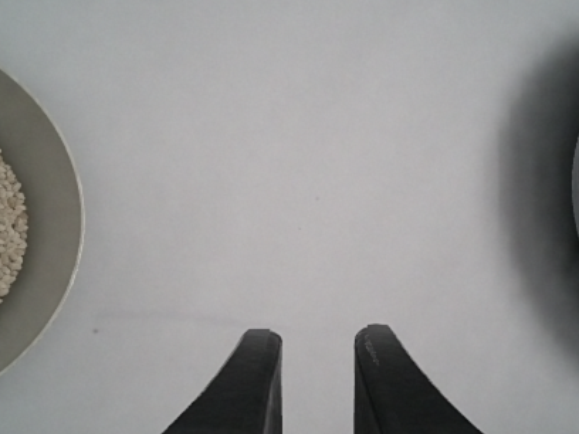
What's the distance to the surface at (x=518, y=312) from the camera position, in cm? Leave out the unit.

38.7

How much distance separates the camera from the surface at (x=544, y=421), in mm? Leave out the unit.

384

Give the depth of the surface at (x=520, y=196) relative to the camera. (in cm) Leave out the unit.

39.8

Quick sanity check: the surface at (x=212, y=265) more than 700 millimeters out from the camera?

No.

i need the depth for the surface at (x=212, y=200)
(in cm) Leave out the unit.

32.7

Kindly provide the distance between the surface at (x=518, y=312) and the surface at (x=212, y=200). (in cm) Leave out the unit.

18.2

